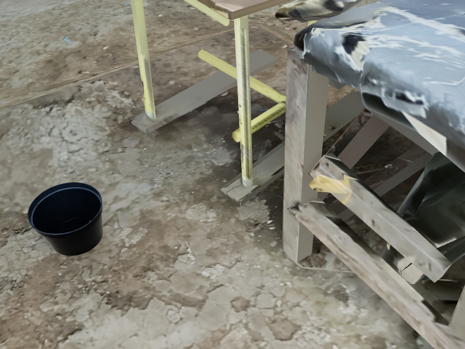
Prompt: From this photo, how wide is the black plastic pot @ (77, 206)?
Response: 0.143 meters

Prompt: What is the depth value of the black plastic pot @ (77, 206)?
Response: 0.994 meters

